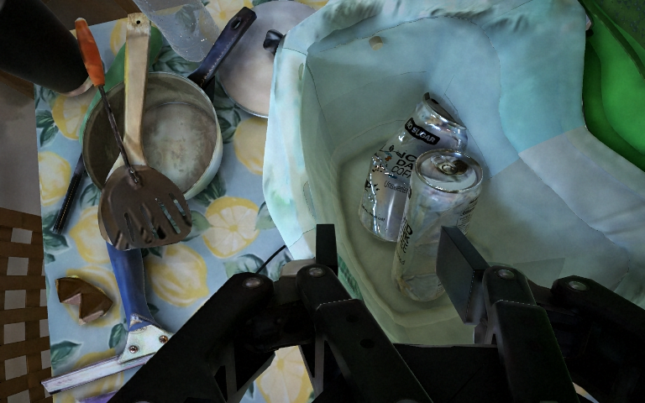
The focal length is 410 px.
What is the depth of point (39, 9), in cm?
43.0
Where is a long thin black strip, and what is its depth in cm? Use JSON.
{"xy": [79, 172], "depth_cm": 50.8}
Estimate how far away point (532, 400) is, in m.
0.074
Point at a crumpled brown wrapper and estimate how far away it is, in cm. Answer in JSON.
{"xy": [86, 300], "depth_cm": 47.3}
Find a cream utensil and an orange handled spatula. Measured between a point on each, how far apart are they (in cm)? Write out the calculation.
Cream utensil: pixel (139, 60), depth ≈ 47.0 cm
Orange handled spatula: pixel (128, 193), depth ≈ 44.1 cm
Difference in the image plane ≈ 15.3 cm
Depth difference = 47.0 - 44.1 = 2.9 cm
Distance = sqrt(difference in the image plane^2 + depth difference^2) = sqrt(15.3^2 + 2.9^2) = 15.6 cm
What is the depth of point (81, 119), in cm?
53.4
